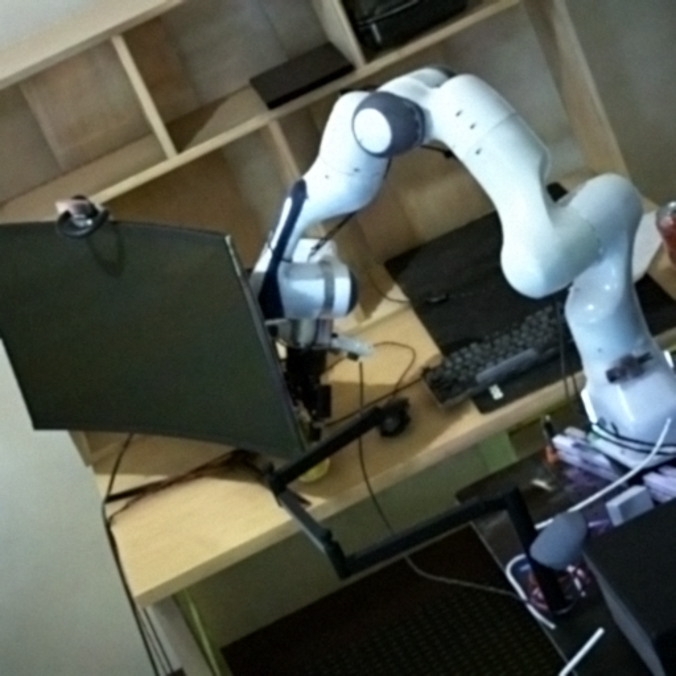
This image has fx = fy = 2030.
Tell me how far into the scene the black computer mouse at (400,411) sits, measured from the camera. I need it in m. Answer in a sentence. In this image, the depth of the black computer mouse at (400,411) is roughly 3.58 m.
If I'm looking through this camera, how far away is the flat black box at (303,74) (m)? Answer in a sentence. From the lens, the flat black box at (303,74) is about 3.89 m away.
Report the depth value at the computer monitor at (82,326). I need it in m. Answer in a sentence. The estimated depth of the computer monitor at (82,326) from the camera is 3.62 m.
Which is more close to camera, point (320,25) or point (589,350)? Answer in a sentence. Of the two, point (320,25) and point (589,350), the one nearest the camera is point (589,350).
